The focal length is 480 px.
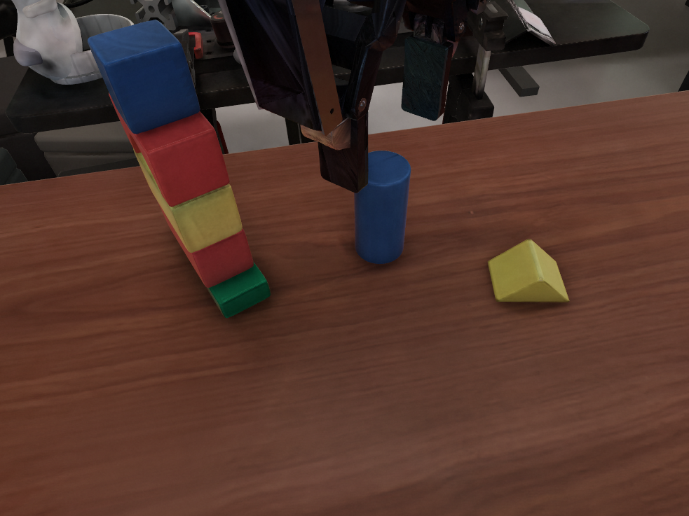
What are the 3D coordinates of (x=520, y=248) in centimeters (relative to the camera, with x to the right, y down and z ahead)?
(9.8, -0.5, 26.3)

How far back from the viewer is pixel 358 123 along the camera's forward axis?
0.179 meters

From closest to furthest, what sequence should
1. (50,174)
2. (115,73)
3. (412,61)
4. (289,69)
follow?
1. (289,69)
2. (115,73)
3. (412,61)
4. (50,174)

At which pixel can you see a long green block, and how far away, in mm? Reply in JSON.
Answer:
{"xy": [229, 299], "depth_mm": 250}

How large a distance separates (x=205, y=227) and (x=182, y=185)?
0.027 metres

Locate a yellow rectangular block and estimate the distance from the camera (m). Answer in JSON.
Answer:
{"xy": [216, 222], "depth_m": 0.227}

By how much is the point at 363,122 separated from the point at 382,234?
0.090 meters

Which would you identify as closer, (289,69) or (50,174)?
(289,69)

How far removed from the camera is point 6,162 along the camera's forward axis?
1.313 metres

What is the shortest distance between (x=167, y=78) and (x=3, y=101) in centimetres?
160.4

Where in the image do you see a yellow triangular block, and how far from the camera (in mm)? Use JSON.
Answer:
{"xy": [523, 275], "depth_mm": 253}

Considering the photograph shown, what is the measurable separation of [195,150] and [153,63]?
0.035m

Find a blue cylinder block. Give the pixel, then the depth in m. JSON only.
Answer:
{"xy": [370, 241], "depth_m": 0.268}

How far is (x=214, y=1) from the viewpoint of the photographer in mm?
492

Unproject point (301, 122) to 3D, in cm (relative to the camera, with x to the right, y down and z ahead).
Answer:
(-1.4, -4.5, 15.7)

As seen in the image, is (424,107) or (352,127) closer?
(352,127)

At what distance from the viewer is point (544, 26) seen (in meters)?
0.458

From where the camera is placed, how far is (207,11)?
1.578 ft

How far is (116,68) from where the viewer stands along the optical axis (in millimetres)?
174

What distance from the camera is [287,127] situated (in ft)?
4.722

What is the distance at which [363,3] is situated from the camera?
0.170 m
